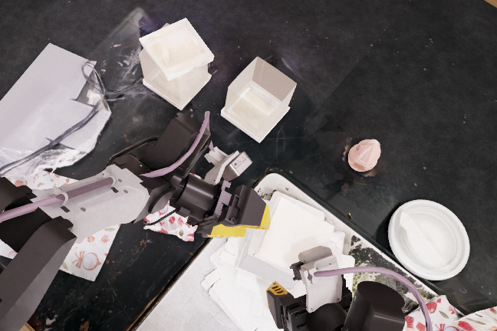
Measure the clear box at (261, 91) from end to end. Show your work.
True size ≈ 12.6 cm
Opposite edges: (239, 123), (278, 69)
Size in pixels = sqrt((278 - 239)^2 + (123 - 69)^2) = 67 px
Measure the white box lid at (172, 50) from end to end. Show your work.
True size ≈ 10.4 cm
Opposite edges: (152, 60), (201, 38)
Size in pixels = sqrt((201 - 152)^2 + (60 - 38)^2) = 54 px
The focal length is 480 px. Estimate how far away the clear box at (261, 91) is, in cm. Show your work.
Depth = focal length * true size / size in pixels = 480 * 12.6 / 67 = 90.3 cm
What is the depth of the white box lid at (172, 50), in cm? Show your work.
Depth = focal length * true size / size in pixels = 480 * 10.4 / 54 = 92.4 cm
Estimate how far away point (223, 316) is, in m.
0.801
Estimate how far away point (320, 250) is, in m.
0.661
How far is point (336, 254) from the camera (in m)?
0.850
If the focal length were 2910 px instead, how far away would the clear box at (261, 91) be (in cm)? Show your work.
Depth = focal length * true size / size in pixels = 2910 * 12.6 / 67 = 547.3 cm
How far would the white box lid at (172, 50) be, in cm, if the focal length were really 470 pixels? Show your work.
Depth = focal length * true size / size in pixels = 470 * 10.4 / 54 = 90.5 cm
